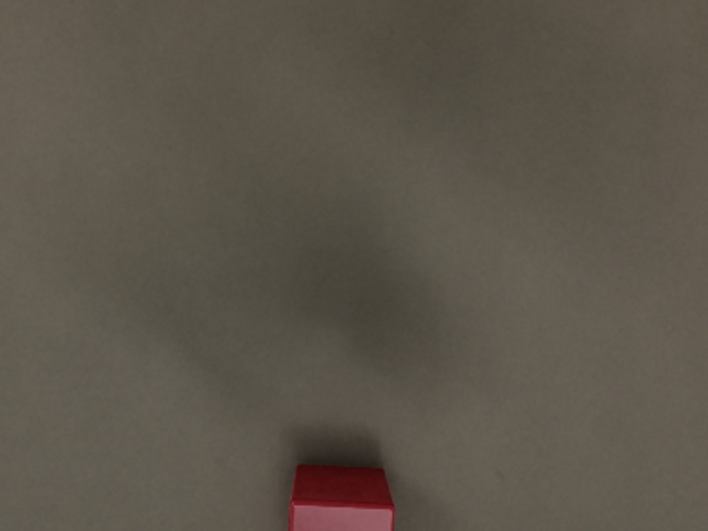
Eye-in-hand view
**Let me know whether the point at column 522, row 462 is farther from the camera than 200 mm.**
yep

**600 mm — is the point at column 177, row 126 closer than that to the camera?**
yep

**Compute the depth of the point at column 533, row 497 in camera coordinates. Use a full sentence.**
From the viewpoint of this photo, the point at column 533, row 497 is 295 mm away.

**How far is the point at column 11, row 185 from where the picture was taken? Use a full sentence.**
The range from the camera to the point at column 11, row 185 is 285 mm.

**Looking at this photo, what's the depth of the point at column 632, row 194? Use a full sentence.**
Measured from the camera, the point at column 632, row 194 is 304 mm away.

